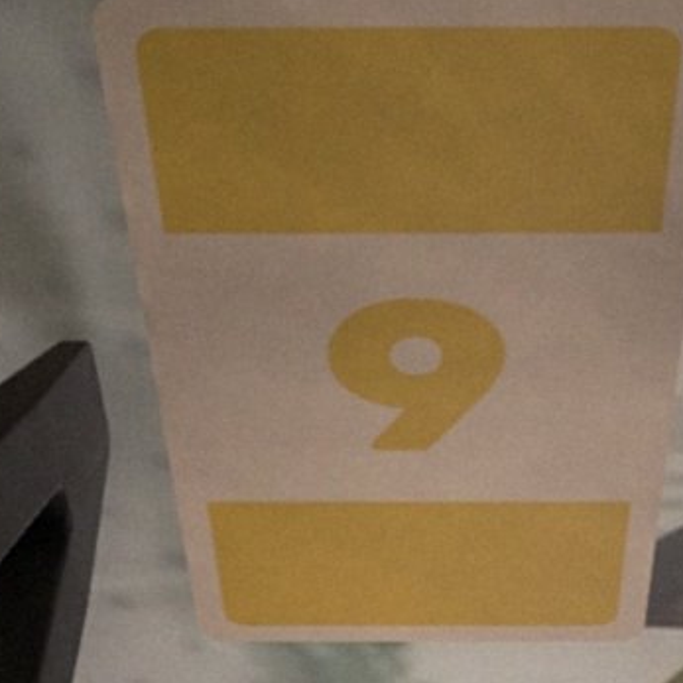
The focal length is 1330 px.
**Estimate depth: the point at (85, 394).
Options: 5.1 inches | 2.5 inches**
5.1 inches

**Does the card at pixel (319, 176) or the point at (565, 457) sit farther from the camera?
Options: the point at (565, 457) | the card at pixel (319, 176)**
the point at (565, 457)

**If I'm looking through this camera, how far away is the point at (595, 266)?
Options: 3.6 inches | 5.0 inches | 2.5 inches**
5.0 inches

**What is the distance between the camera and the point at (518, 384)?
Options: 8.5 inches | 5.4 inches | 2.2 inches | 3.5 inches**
5.4 inches

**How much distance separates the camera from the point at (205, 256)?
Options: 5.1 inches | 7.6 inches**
5.1 inches

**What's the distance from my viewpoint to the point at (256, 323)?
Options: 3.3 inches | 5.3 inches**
5.3 inches

